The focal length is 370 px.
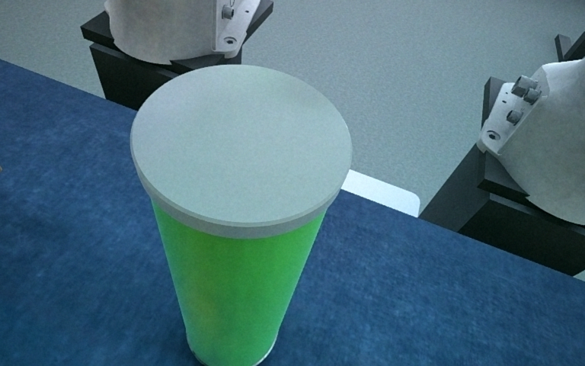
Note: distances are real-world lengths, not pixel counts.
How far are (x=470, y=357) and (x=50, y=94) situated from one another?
0.472 metres

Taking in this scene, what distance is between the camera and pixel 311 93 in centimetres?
13.6

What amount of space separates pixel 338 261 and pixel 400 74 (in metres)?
1.673

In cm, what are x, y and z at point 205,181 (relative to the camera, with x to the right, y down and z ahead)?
(-2.5, -0.1, 10.6)

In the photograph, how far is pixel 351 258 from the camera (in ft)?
1.086

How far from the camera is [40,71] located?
4.801 feet

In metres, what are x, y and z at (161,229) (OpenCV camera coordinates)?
(-0.047, 0.017, 0.133)

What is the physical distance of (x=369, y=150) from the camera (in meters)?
1.466

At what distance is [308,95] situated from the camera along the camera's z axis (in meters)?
0.135

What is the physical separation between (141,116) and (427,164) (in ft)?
4.826

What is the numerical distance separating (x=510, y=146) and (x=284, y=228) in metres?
0.382

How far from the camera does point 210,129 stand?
0.118 m

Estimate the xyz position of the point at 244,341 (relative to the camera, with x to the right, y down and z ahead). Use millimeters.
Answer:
(-26, 86, 202)

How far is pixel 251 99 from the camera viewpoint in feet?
0.425

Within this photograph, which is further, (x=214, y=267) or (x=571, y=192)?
(x=571, y=192)

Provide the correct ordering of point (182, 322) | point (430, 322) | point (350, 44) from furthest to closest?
1. point (350, 44)
2. point (430, 322)
3. point (182, 322)

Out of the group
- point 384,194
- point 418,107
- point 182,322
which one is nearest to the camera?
point 182,322

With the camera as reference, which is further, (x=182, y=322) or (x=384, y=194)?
(x=384, y=194)

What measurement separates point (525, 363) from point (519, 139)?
21.8 cm

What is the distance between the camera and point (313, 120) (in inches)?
5.03

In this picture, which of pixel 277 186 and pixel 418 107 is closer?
pixel 277 186

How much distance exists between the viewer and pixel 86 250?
30.0cm

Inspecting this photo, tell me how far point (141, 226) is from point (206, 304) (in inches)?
7.35
